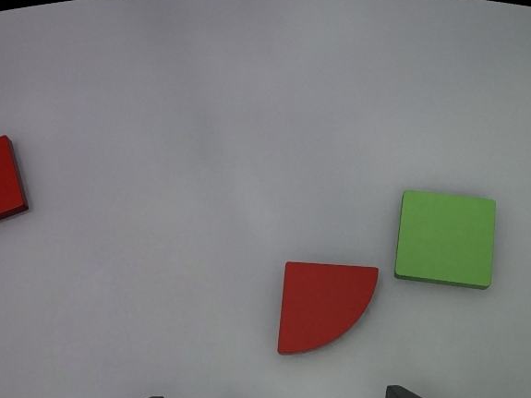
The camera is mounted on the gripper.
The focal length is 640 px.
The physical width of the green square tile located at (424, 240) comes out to 1.0 inches.
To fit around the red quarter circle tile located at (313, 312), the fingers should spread 0.8 inches.
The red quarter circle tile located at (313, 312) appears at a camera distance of 6.6 inches.
